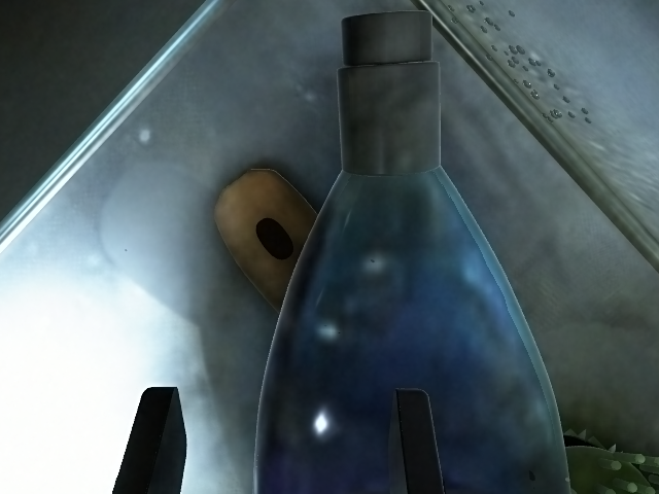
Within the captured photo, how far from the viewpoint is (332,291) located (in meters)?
0.188

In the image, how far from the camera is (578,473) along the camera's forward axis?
25.1 centimetres

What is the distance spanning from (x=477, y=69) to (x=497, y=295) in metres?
0.094

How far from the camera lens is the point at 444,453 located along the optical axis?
0.189 metres

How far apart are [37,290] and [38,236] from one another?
0.073 ft

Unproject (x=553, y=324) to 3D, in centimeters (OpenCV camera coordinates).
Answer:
(9.4, 3.3, 25.9)

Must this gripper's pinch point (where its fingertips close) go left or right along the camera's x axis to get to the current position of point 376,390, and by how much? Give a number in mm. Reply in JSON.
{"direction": "right", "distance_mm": 23}

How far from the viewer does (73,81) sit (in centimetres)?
17.6

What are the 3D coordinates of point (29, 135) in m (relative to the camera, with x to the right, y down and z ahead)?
(-0.090, -0.033, 0.181)

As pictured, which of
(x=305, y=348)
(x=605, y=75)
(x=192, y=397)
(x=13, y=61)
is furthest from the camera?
(x=192, y=397)

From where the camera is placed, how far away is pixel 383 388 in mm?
187

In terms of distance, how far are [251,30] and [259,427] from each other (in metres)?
0.143

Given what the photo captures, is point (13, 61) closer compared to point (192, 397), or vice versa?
point (13, 61)

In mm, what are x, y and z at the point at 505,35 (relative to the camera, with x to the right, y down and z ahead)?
(57, -69, 201)

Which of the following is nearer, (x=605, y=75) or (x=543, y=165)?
(x=605, y=75)

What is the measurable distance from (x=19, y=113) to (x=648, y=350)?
0.825ft

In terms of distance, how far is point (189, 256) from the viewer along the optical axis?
0.244m

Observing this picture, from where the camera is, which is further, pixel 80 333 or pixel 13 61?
pixel 80 333

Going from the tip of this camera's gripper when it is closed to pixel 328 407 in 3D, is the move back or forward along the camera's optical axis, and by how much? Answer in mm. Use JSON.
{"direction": "forward", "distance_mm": 54}

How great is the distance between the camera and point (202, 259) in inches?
9.62

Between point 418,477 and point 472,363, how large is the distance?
0.081m

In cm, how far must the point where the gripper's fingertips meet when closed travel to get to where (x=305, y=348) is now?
5.6

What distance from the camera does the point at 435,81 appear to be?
179mm

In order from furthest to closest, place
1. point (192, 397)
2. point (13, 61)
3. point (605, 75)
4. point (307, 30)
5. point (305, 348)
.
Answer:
1. point (192, 397)
2. point (307, 30)
3. point (305, 348)
4. point (605, 75)
5. point (13, 61)

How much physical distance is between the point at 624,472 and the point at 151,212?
218mm

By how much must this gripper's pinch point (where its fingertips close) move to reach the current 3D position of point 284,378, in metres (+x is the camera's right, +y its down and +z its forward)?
(-0.005, 0.006, 0.059)

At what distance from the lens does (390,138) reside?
177mm
